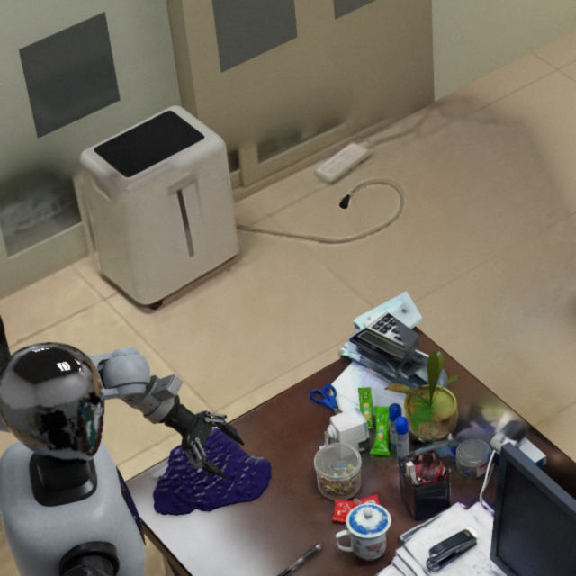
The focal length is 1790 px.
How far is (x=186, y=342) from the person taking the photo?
523.7cm

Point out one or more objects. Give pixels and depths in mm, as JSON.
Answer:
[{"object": "black stapler", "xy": [456, 547], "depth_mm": 3504}, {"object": "lidded mug", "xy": [357, 520], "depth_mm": 3561}, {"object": "small potted plant", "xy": [427, 418], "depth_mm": 3828}, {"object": "blue scissors", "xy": [331, 404], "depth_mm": 3945}, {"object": "green snack bar", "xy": [380, 442], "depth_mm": 3832}, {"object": "white boxy appliance", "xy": [157, 214], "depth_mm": 5137}]

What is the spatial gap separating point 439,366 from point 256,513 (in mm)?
501

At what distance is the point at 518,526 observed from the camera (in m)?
3.338

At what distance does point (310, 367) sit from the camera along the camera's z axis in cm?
512.3

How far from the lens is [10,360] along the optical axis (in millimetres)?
2874

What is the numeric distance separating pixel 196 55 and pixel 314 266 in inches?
28.86

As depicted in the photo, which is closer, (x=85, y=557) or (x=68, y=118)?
(x=85, y=557)

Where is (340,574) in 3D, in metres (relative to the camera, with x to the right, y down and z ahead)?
(0.106, 0.577, 3.605)

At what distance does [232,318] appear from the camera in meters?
5.300

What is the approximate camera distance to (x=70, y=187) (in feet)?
17.583

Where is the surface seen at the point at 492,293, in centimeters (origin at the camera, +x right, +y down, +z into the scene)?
(60.4, 1.7, 529.0)

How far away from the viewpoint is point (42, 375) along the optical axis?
9.323 feet

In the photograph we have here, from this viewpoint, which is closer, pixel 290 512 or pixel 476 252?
pixel 290 512

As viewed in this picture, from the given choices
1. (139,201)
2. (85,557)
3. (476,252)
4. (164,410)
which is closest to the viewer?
(85,557)

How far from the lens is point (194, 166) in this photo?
512.9 centimetres

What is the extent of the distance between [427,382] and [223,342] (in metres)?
1.372

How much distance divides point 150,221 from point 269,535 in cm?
164.1
